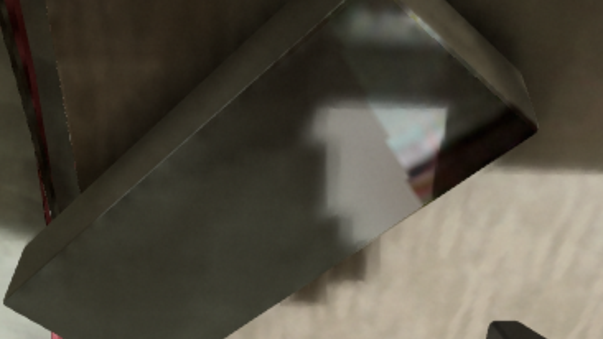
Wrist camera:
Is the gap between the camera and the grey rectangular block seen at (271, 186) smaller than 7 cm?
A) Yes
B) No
B

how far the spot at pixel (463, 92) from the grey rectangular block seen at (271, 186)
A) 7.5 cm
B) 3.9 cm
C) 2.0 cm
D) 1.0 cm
B

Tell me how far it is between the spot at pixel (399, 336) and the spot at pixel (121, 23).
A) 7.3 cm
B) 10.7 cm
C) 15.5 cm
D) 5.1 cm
B

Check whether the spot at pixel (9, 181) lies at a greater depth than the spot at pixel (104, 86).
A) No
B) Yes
B

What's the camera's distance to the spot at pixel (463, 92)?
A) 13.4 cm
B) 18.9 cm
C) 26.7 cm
A

